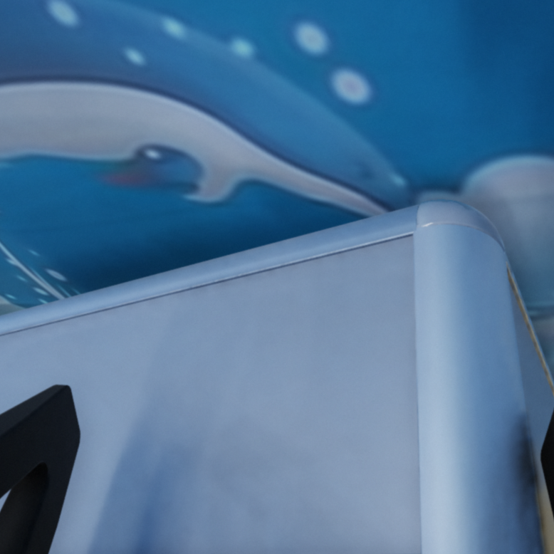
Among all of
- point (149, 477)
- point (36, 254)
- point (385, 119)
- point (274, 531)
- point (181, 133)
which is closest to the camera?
point (274, 531)

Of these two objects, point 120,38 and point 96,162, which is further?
point 96,162

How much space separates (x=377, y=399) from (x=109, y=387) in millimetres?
72

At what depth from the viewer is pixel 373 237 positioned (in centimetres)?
13.6

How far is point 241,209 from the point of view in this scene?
8.16 inches

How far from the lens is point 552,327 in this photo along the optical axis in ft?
0.706

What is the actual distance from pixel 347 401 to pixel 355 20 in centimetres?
7.8

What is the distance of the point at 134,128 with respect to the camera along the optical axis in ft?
0.594

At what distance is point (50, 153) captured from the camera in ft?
0.646

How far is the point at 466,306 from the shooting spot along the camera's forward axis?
11.7 cm

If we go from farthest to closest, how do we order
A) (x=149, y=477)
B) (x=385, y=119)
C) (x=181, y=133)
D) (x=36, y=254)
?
(x=36, y=254) → (x=181, y=133) → (x=385, y=119) → (x=149, y=477)

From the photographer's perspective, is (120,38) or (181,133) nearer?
(120,38)

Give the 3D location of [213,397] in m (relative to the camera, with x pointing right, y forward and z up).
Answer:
(-0.014, 0.133, -0.027)

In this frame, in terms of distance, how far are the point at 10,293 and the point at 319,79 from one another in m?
0.261

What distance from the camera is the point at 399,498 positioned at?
0.329 ft

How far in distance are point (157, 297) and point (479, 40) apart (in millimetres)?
98

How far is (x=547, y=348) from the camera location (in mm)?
232

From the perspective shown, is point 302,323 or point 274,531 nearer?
point 274,531

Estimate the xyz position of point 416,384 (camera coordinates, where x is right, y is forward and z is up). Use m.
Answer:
(0.026, 0.111, -0.020)

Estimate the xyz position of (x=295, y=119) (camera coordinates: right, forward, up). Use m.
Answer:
(0.005, 0.160, 0.041)

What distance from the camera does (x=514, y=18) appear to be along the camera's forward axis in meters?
0.117

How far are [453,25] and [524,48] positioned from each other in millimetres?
15

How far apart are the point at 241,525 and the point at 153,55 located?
0.371 ft
